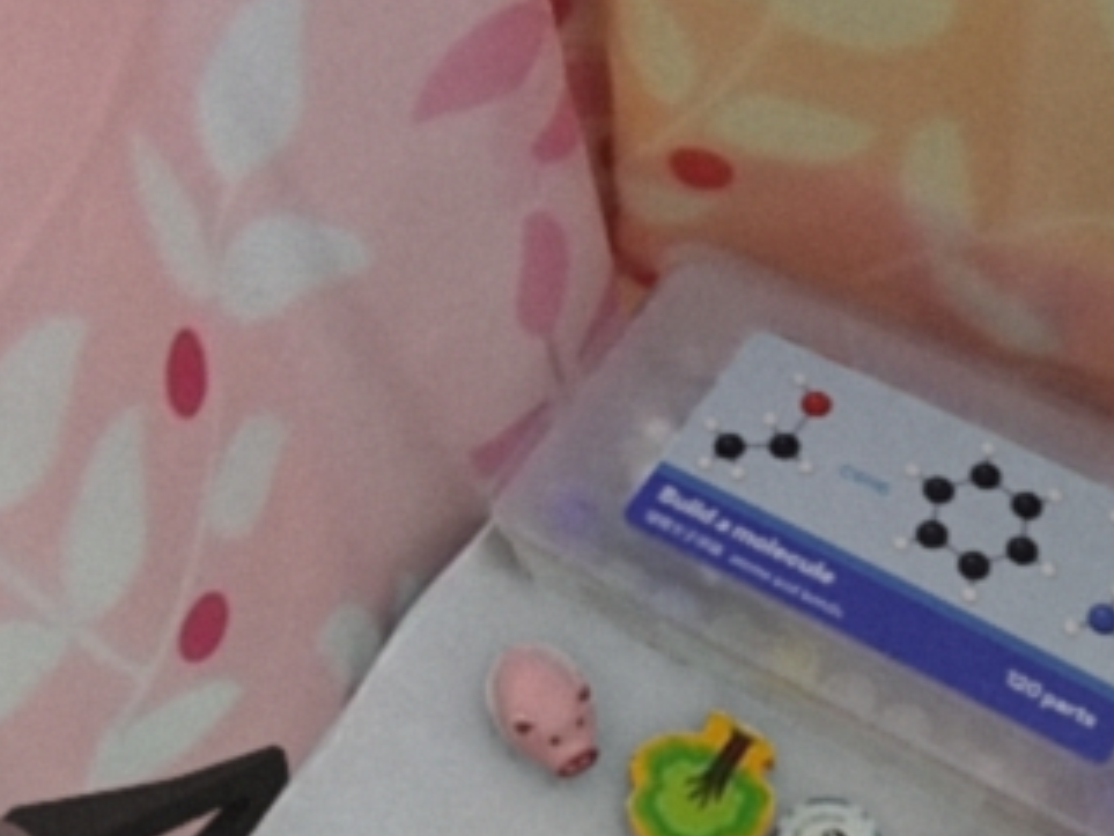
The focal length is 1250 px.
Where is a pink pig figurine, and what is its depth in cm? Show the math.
Pixel: (546, 712)
Edge pixels: (496, 657), (598, 759)
Size in pixels = √((598 − 496)² + (759 − 657)²) = 144 px
Real size ≈ 5.3 cm
Depth = focal length × real size / size in pixels = 1250 × 5.3 / 144 = 46.0 cm
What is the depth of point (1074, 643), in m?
0.402
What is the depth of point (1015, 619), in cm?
40.9
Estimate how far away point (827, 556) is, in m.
0.430
